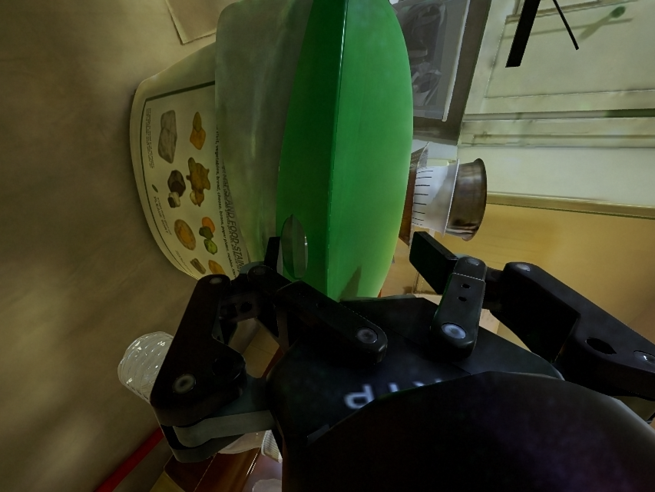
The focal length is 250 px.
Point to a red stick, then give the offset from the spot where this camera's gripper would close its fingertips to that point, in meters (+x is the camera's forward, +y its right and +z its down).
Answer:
(121, 469), offset (0.092, -0.249, 0.262)

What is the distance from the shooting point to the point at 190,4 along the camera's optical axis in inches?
9.97

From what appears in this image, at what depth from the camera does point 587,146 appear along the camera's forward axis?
1.189m

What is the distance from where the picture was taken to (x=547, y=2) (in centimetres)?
97.4

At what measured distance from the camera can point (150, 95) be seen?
0.199 m

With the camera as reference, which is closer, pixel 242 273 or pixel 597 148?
pixel 242 273

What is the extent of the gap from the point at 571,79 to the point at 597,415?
4.977 ft

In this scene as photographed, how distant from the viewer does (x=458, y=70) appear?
1425 mm

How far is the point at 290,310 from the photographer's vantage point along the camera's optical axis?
89 mm

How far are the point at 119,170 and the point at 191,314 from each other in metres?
0.224

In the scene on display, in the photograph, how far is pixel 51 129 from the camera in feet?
0.557

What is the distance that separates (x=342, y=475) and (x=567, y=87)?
1.546 metres

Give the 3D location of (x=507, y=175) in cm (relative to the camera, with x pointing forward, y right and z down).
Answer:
(106.2, 68.2, -27.3)

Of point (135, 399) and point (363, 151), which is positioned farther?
point (135, 399)

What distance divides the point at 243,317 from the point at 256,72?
0.130 m

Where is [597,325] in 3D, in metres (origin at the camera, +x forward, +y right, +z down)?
(0.089, 0.083, 0.025)

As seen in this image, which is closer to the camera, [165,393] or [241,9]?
[165,393]

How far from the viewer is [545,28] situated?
1.019m
